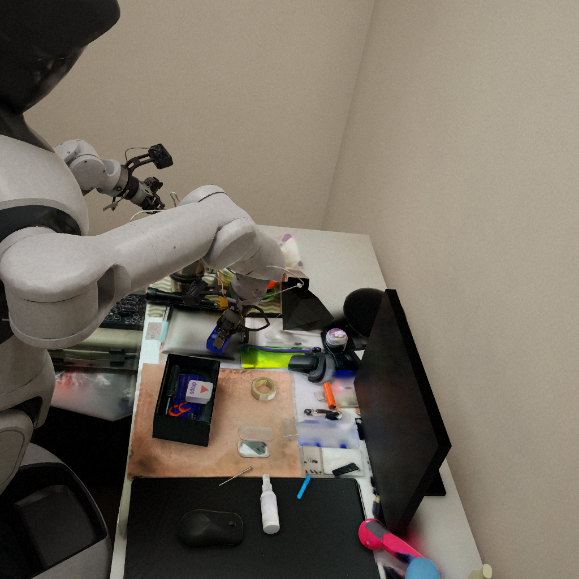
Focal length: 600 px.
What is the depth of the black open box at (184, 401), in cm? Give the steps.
True size ≈ 18.7 cm
Edge pixels: (179, 442), (191, 356)
Apparent size = √((191 - 179)² + (442 - 356)²) = 87 px
Distance from the camera = focal length × true size / apparent size = 600 × 18.7 / 87 = 129.0 cm
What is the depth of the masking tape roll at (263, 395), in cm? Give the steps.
True size ≈ 5.6 cm
Edge pixels: (251, 386), (275, 391)
Apparent size = √((275 - 251)² + (391 - 386)²) = 25 px
Distance from the camera = focal length × true size / apparent size = 600 × 5.6 / 25 = 134.4 cm
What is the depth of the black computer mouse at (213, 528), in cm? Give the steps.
True size ≈ 11.8 cm
Edge pixels: (177, 528), (242, 528)
Apparent size = 242 - 177 = 65 px
Distance from the camera = focal length × true size / apparent size = 600 × 11.8 / 65 = 108.9 cm
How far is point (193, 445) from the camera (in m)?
1.232
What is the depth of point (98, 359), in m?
1.658
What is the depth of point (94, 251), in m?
0.772
